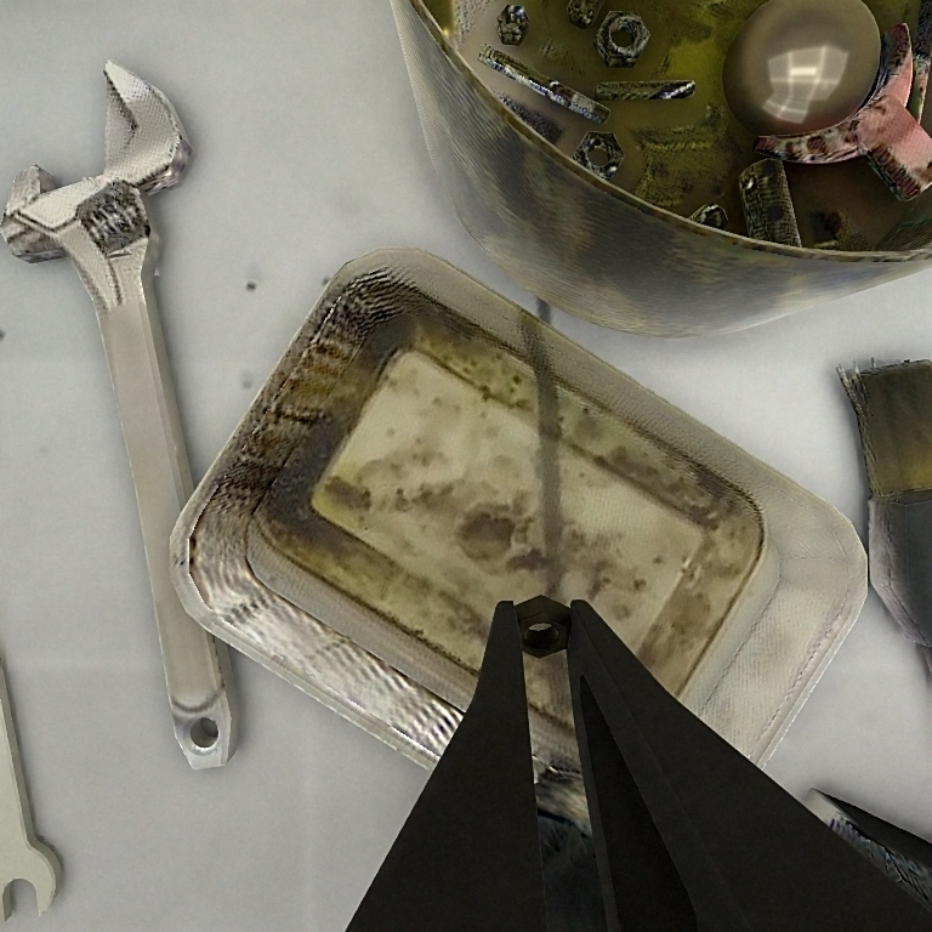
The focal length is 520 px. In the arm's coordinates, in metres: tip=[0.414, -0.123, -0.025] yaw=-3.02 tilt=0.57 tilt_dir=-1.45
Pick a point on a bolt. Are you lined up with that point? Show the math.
Bolt: at (597, 115)
Where the gripper would land: (516, 572)
Offset right in the image ≈ 0.022 m
Offset up in the image ≈ 0.138 m
Image right, in the arm's axes = (cos(yaw), sin(yaw)) = (cos(-3.02), sin(-3.02)) = (-0.993, -0.121)
Image up, in the arm's axes = (-sin(yaw), cos(yaw)) = (0.121, -0.993)
Move = offset right × image right + offset up × image up = 0.022 × (-0.993, -0.121) + 0.138 × (0.121, -0.993) = (-0.005, -0.140) m
New position = tip + move = (0.414, -0.123) + (-0.005, -0.140) = (0.409, -0.263) m
Length of the move = √((-0.005)² + (-0.140)²) = 0.140 m
Lined up (within 0.02 m)? 0.140 ≥ 0.02, so no
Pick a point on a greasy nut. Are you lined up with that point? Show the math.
Greasy nut: at (624, 60)
Where the gripper would land: (516, 572)
Offset right in the image ≈ 0.030 m
Offset up in the image ≈ 0.154 m
Image right, in the arm's axes = (cos(yaw), sin(yaw)) = (cos(-3.02), sin(-3.02)) = (-0.993, -0.121)
Image up, in the arm's axes = (-sin(yaw), cos(yaw)) = (0.121, -0.993)
Move = offset right × image right + offset up × image up = 0.030 × (-0.993, -0.121) + 0.154 × (0.121, -0.993) = (-0.011, -0.157) m
New position = tip + move = (0.414, -0.123) + (-0.011, -0.157) = (0.403, -0.280) m
Length of the move = √((-0.011)² + (-0.157)²) = 0.157 m
Lined up (within 0.02 m)? 0.157 ≥ 0.02, so no
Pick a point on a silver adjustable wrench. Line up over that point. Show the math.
Silver adjustable wrench: at (140, 120)
Where the gripper would land: (516, 572)
Offset right in the image ≈ -0.118 m
Offset up in the image ≈ 0.140 m
Image right, in the arm's axes = (cos(yaw), sin(yaw)) = (cos(-3.02), sin(-3.02)) = (-0.993, -0.121)
Image up, in the arm's axes = (-sin(yaw), cos(yaw)) = (0.121, -0.993)
Move = offset right × image right + offset up × image up = -0.118 × (-0.993, -0.121) + 0.140 × (0.121, -0.993) = (0.134, -0.125) m
New position = tip + move = (0.414, -0.123) + (0.134, -0.125) = (0.548, -0.248) m
Length of the move = √(0.134² + (-0.125)²) = 0.183 m
Lined up before the move (within 0.02 m)? 0.183 ≥ 0.02, so no
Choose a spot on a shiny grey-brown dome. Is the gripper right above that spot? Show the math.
Shiny grey-brown dome: at (810, 101)
Where the gripper would land: (516, 572)
Offset right in the image ≈ 0.078 m
Offset up in the image ≈ 0.136 m
Image right, in the arm's axes = (cos(yaw), sin(yaw)) = (cos(-3.02), sin(-3.02)) = (-0.993, -0.121)
Image up, in the arm's axes = (-sin(yaw), cos(yaw)) = (0.121, -0.993)
Move = offset right × image right + offset up × image up = 0.078 × (-0.993, -0.121) + 0.136 × (0.121, -0.993) = (-0.061, -0.144) m
New position = tip + move = (0.414, -0.123) + (-0.061, -0.144) = (0.353, -0.267) m
Length of the move = √((-0.061)² + (-0.144)²) = 0.156 m
Lined up (within 0.02 m)? 0.156 ≥ 0.02, so no
